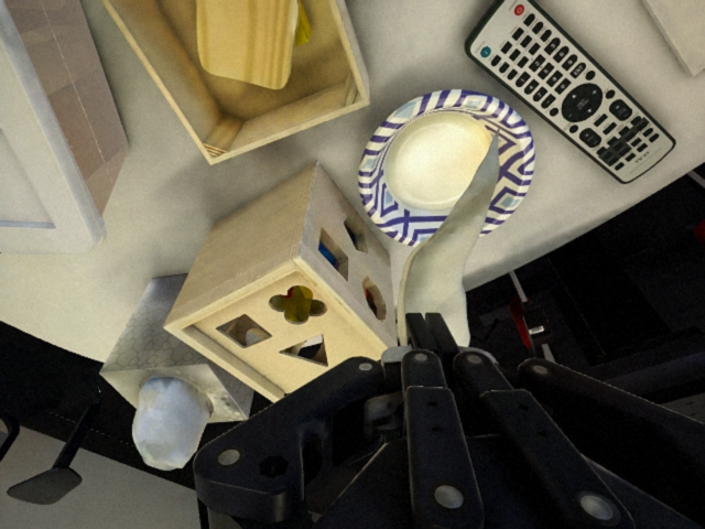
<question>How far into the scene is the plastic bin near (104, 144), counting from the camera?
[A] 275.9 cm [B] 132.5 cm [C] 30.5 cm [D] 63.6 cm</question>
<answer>C</answer>
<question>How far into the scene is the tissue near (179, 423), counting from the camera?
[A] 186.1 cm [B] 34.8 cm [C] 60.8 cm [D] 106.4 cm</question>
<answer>B</answer>
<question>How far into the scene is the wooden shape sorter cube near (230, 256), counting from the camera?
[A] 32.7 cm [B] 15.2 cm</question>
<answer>A</answer>
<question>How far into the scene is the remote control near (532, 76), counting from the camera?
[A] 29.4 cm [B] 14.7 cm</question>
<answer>A</answer>
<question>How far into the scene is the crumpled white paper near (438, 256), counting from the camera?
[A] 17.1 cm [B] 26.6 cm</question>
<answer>A</answer>
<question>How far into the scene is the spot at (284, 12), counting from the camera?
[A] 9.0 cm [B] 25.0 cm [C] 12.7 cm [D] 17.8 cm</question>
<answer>B</answer>
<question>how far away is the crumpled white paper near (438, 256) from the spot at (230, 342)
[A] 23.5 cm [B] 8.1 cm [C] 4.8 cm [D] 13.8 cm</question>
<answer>A</answer>
